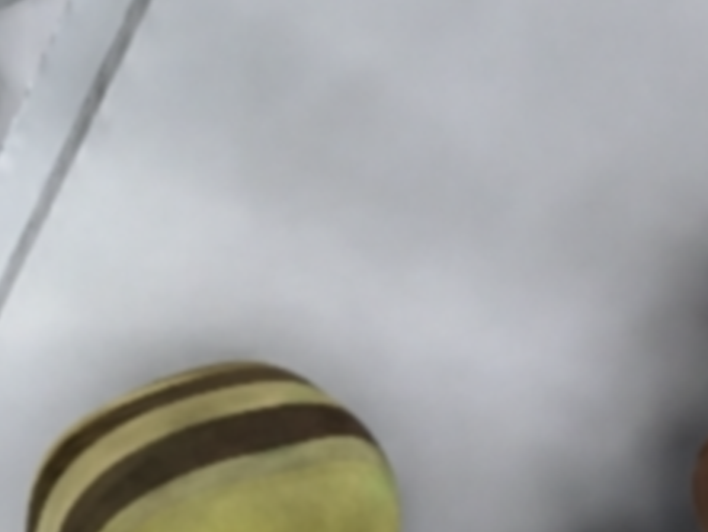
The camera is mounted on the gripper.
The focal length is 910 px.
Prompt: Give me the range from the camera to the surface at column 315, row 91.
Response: roughly 5.5 inches

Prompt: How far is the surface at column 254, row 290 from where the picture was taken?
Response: roughly 5.8 inches

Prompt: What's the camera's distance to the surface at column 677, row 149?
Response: roughly 6.0 inches

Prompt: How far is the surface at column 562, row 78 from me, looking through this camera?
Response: roughly 5.7 inches

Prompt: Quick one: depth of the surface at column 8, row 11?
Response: roughly 18.7 inches

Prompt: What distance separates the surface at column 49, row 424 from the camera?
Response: roughly 5.9 inches

